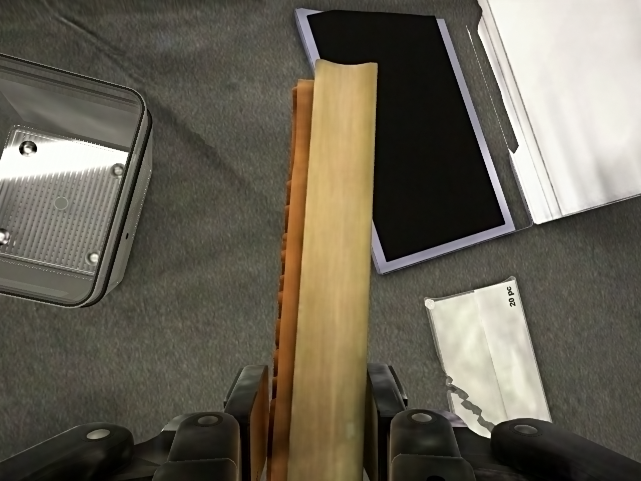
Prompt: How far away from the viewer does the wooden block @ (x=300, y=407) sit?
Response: 11.9 centimeters

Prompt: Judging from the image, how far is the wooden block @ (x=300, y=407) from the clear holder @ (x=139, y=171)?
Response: 16.6 centimeters

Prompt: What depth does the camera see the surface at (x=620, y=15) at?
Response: 29.6 centimeters

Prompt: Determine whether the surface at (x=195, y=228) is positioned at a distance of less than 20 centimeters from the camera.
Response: no

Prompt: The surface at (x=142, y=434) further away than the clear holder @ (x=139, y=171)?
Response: yes

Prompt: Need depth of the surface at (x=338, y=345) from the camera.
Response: 12.5 centimeters

